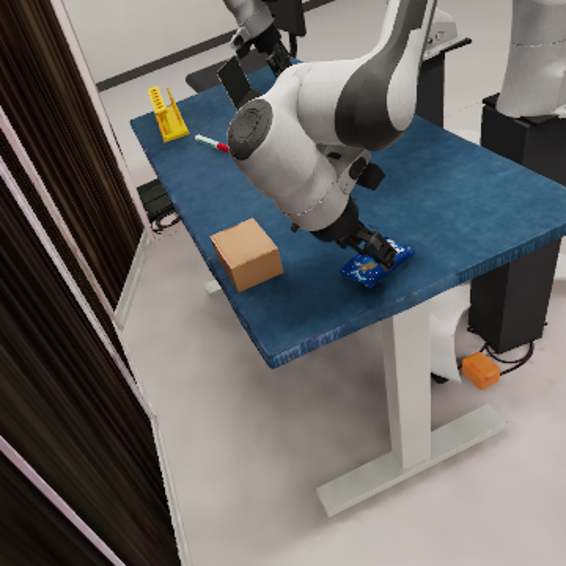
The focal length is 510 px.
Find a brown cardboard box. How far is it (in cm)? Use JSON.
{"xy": [233, 246], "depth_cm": 89.0}
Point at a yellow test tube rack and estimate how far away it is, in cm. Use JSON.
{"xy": [164, 117], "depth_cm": 142.6}
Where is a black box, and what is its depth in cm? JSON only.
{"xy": [235, 87], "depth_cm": 113.9}
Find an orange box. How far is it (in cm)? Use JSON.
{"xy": [480, 363], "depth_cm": 142.0}
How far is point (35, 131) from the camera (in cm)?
160.4
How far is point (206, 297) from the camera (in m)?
2.02
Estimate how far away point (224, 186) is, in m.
1.18
